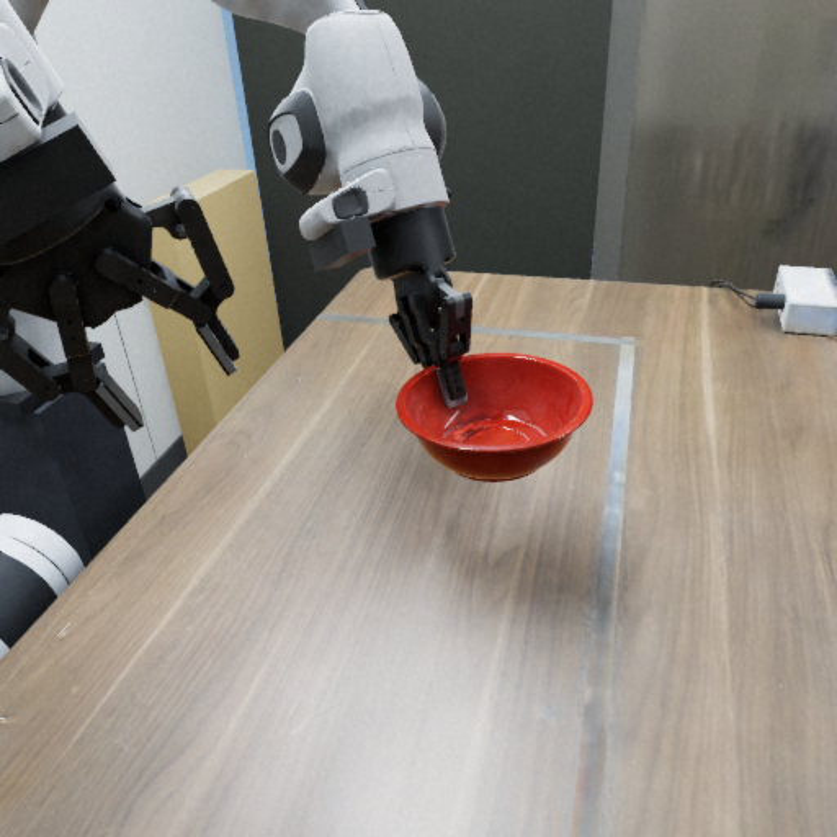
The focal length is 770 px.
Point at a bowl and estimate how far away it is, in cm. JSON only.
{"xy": [501, 432], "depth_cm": 69.0}
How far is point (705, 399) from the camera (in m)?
0.914
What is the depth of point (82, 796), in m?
0.522
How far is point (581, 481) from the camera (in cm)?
79.1
